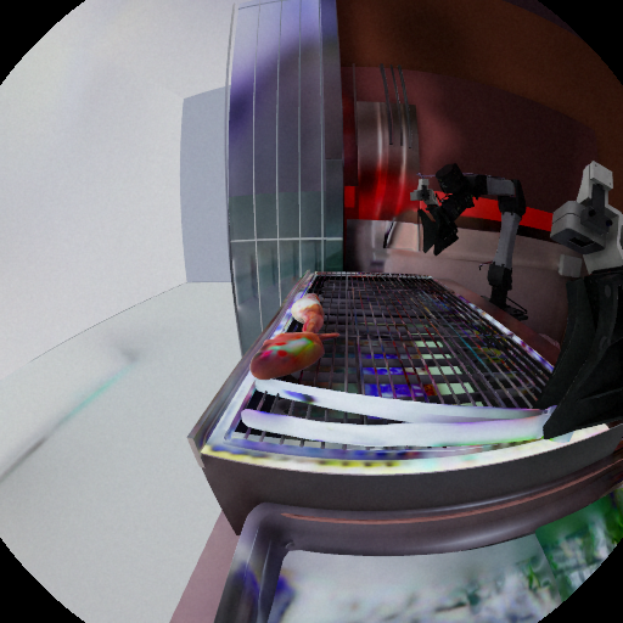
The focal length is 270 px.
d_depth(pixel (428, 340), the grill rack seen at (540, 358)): 141 millimetres
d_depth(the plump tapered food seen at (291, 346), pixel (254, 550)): 127 millimetres
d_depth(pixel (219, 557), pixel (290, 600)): 102 millimetres
